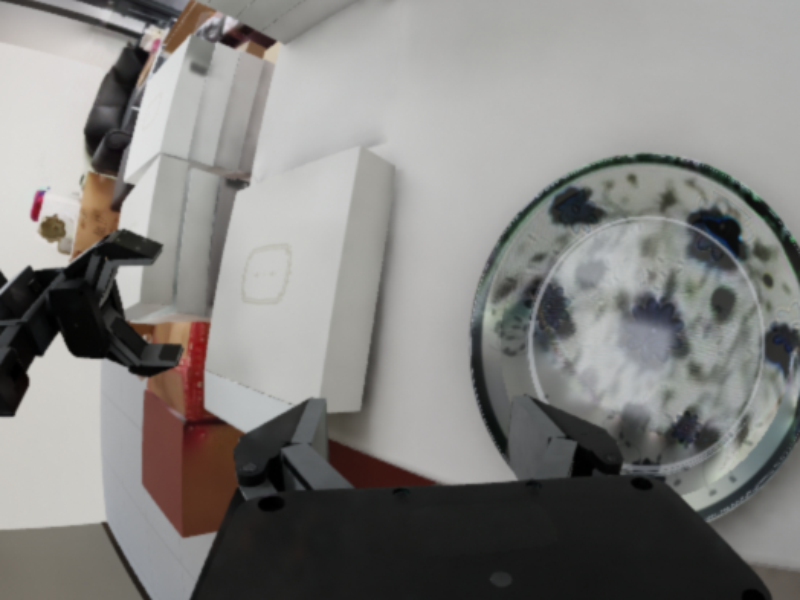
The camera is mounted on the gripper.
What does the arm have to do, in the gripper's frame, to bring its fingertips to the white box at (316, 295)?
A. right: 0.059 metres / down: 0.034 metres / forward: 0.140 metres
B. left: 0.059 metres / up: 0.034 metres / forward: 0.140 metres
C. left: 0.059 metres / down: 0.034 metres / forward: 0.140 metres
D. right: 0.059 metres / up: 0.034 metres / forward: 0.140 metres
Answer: B
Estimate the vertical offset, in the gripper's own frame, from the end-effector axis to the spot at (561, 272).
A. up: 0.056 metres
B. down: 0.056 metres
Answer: A
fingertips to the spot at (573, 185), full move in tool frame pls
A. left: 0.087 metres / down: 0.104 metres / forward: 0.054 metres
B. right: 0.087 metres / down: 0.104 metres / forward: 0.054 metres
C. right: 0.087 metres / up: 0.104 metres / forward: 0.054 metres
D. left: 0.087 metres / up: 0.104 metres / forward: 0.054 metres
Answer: C
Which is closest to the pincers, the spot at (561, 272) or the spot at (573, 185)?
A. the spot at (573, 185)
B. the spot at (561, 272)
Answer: B
